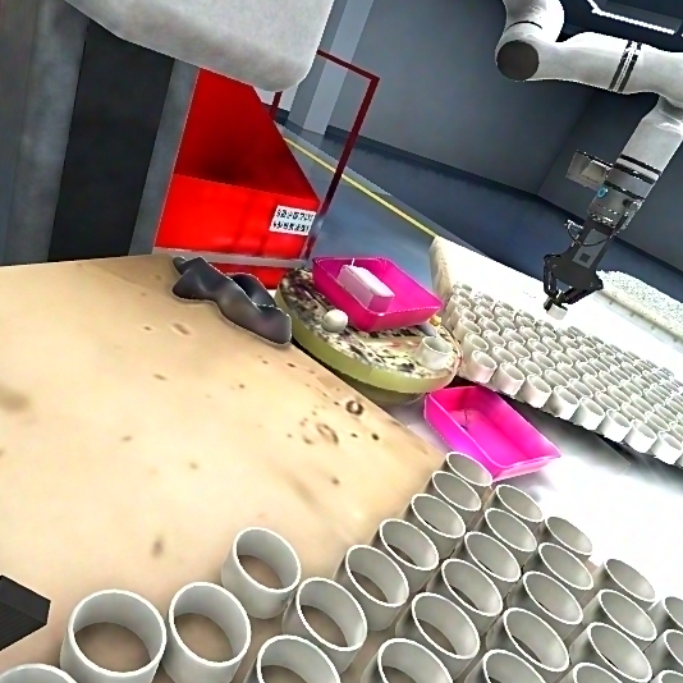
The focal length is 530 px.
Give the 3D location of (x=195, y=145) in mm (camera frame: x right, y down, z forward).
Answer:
(-510, -686, 1848)

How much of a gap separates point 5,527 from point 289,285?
12.90 inches

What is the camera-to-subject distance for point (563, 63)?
654mm

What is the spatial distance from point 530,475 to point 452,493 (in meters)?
0.177

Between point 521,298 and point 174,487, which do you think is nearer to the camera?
point 174,487

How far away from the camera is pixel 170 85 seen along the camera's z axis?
1.963 feet

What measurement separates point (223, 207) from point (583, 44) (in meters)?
1.624

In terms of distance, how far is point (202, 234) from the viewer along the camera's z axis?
2083mm

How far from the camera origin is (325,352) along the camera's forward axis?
17.53 inches

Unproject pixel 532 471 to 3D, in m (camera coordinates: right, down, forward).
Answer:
(0.176, 0.119, 0.482)

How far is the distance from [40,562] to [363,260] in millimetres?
416

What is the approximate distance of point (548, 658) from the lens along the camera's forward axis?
0.259 metres

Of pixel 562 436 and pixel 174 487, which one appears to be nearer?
pixel 174 487

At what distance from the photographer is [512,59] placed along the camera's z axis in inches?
26.27

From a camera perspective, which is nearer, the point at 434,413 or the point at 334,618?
the point at 334,618

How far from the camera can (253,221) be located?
86.36 inches

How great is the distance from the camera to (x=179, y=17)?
0.397m
